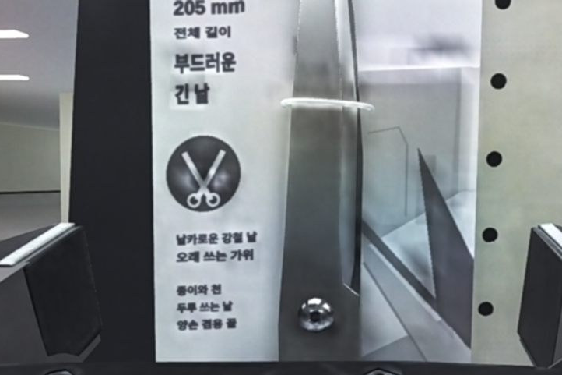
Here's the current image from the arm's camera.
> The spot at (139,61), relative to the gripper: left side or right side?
left
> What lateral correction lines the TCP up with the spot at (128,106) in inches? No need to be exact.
4 inches left
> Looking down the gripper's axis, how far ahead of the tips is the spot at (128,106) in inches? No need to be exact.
6 inches
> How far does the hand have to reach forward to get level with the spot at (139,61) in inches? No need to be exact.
7 inches
